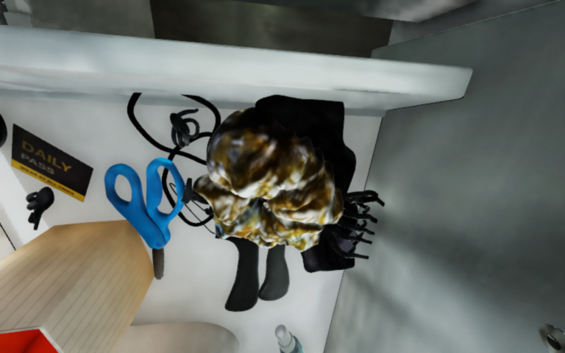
### Find which of the point at (253, 134) and the wide black comb at pixel (241, 286) lies farther from the camera.
the wide black comb at pixel (241, 286)

### So how far away from us is the dark grey comb at pixel (270, 290) in this picture?
241 millimetres

### Out of the point at (550, 189) and the point at (483, 303), which is closer in?
the point at (550, 189)

### Camera distance of the point at (412, 148)?
146 millimetres

